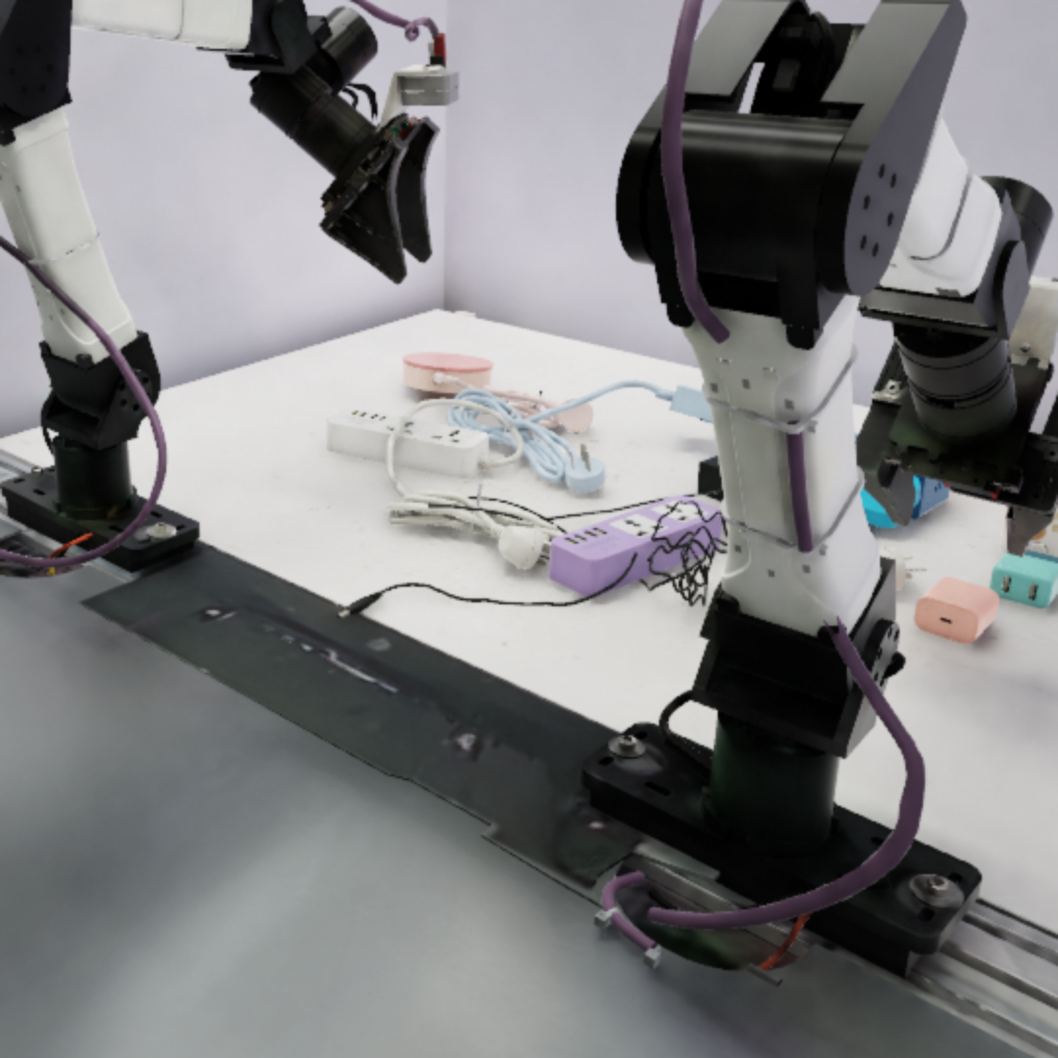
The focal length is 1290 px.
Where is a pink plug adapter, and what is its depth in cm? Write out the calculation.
Location: (965, 617)
Endpoints: (921, 597), (993, 621)
Size in the image = √((993 - 921)² + (621 - 597)²) = 76 px
Real size ≈ 5.2 cm
Depth = focal length × real size / size in the image = 1290 × 5.2 / 76 = 88.3 cm
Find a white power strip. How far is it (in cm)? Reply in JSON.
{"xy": [454, 440], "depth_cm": 121.1}
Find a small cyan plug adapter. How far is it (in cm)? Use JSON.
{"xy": [1025, 573], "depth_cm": 94.8}
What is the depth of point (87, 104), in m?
1.33
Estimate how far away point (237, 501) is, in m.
1.16
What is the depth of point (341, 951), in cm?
63.1
